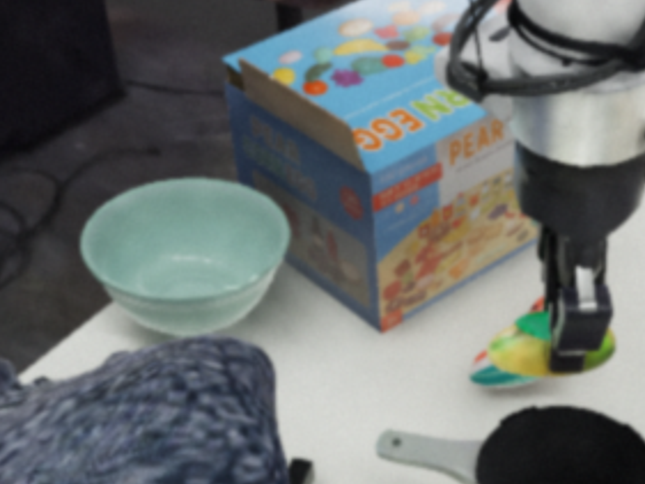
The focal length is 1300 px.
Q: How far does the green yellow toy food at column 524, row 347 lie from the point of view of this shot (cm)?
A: Maybe 82.0 centimeters.
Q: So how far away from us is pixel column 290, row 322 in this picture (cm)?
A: Somewhere near 109.7 centimeters.
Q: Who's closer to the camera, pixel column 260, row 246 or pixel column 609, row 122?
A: Pixel column 609, row 122 is in front.
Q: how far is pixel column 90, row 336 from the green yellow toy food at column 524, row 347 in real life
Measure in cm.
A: 42.9 centimeters or so.
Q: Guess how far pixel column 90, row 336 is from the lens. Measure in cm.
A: 110.2 centimeters.
